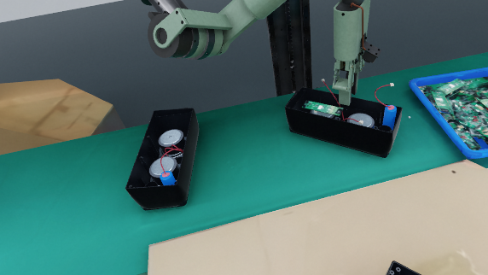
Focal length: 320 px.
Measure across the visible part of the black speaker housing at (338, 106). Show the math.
True size ≈ 22.9 cm
Endpoints: (294, 94), (400, 123)
Size in the image = sqrt((400 - 294)^2 + (123 - 94)^2) = 110 px
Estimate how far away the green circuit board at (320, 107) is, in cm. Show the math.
True size ≈ 8.2 cm
Endpoints: (303, 104), (341, 112)
Size in the image = sqrt((341 - 303)^2 + (112 - 104)^2) = 39 px
Distance = focal length * true size / size in the image = 320 * 8.2 / 39 = 67.3 cm
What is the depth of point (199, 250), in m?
0.497
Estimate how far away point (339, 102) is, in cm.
66.2
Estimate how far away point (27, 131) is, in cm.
140.3
